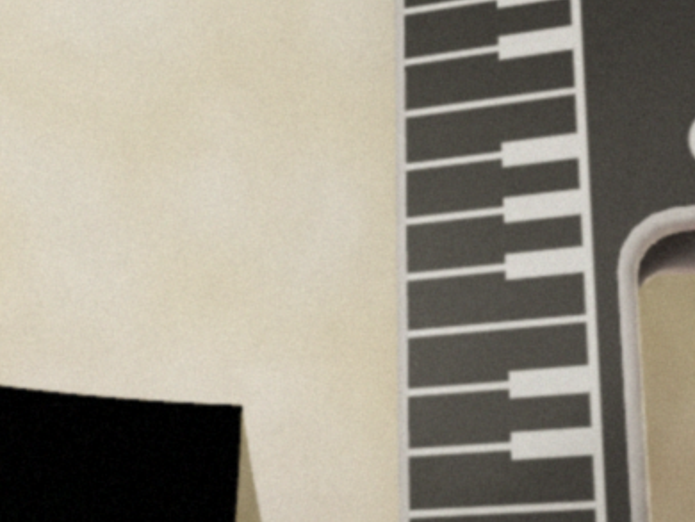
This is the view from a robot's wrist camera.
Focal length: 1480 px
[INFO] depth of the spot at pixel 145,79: 7.8 inches.
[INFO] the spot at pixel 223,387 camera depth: 7.6 inches.
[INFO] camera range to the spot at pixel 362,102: 7.8 inches.
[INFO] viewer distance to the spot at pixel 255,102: 7.8 inches.
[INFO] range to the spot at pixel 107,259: 7.7 inches.
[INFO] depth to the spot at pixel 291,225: 7.7 inches.
